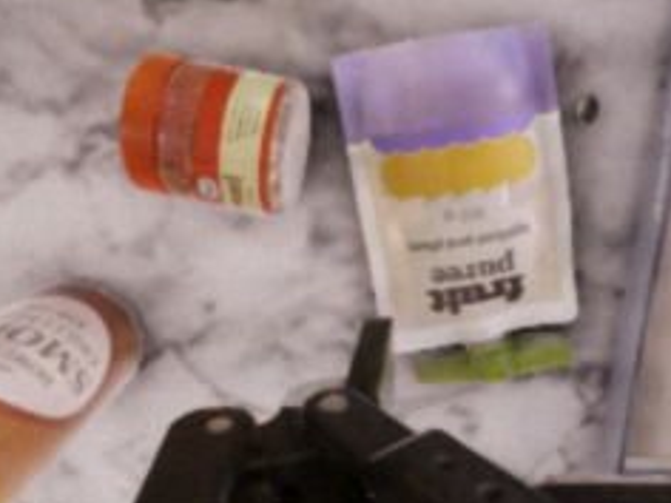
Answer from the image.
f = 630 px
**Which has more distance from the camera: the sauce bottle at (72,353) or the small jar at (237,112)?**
The sauce bottle.

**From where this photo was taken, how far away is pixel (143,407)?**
Approx. 286 mm.

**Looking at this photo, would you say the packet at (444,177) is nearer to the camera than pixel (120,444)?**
Yes.

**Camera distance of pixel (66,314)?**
Approx. 245 mm.

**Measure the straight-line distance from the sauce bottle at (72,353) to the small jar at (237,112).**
Approx. 100 mm.

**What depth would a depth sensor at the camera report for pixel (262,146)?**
Approx. 198 mm.

